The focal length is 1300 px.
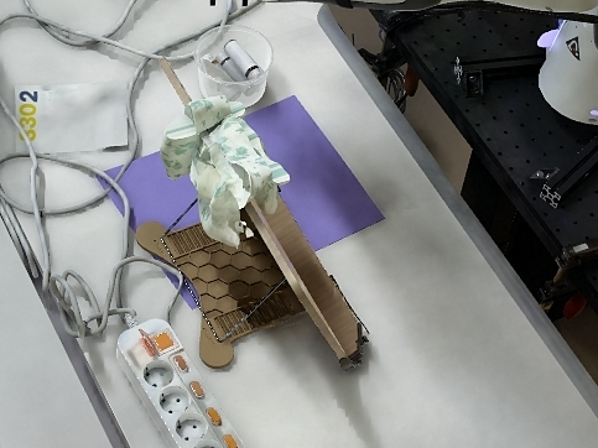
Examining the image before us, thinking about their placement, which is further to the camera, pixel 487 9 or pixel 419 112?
pixel 419 112

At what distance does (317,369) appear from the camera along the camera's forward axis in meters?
1.711

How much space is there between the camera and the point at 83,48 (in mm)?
2009

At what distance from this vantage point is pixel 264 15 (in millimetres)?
2073

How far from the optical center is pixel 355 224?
1.847m

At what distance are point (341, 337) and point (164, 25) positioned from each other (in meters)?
0.631

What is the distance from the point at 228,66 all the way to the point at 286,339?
45.0cm

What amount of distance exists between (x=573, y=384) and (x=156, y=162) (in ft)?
2.189

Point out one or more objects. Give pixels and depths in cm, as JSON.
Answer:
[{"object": "white cable", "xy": [129, 115], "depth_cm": 191.6}, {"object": "patterned cloth", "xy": [238, 157], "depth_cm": 155.1}, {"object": "small bottle", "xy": [240, 55], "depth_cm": 193.0}]

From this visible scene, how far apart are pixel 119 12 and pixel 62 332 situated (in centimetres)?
53.2

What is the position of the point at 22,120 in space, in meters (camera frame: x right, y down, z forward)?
(-0.404, -0.151, 1.915)

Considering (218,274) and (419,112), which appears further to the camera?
(419,112)

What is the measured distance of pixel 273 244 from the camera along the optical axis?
151.4cm

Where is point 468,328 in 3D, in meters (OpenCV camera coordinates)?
(0.230, 0.142, 1.760)

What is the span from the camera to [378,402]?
168.7 centimetres

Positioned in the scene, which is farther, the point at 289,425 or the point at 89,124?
the point at 89,124

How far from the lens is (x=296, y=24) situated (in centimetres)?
206.6

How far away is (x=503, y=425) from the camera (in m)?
1.679
